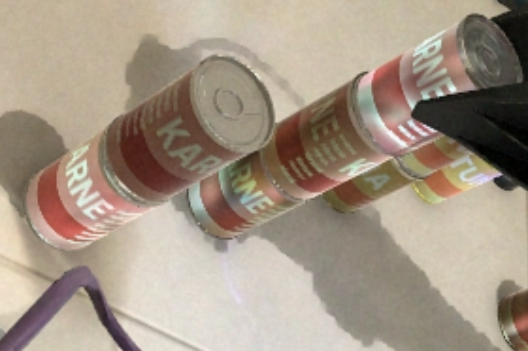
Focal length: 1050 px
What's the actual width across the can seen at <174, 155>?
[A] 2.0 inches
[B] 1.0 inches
[A] 2.0 inches
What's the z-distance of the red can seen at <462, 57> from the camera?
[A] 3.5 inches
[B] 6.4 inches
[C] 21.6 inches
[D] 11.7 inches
[C] 21.6 inches
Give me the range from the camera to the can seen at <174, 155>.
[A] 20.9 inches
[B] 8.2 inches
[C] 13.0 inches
[A] 20.9 inches
